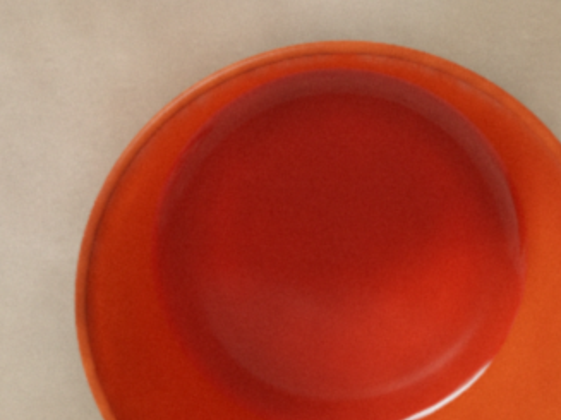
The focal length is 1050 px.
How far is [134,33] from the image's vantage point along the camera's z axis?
187 millimetres

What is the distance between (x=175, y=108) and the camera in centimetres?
13.7

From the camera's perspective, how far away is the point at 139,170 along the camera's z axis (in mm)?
150

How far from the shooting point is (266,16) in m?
0.19

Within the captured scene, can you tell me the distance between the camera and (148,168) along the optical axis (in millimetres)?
156

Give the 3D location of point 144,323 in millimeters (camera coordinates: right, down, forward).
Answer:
(-22, 18, 171)

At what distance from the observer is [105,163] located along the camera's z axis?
191 mm

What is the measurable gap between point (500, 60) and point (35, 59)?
3.28 inches

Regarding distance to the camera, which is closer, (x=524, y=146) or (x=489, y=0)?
(x=524, y=146)

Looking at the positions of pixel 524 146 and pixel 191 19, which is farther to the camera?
pixel 191 19

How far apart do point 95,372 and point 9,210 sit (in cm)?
5.9

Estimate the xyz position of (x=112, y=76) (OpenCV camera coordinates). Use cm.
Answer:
(-3.0, -2.4, 18.8)

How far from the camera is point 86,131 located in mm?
190

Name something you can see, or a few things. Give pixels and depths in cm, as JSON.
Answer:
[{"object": "orange cup", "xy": [357, 254], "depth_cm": 18.1}]

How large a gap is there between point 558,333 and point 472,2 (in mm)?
62

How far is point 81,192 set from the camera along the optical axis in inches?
7.56
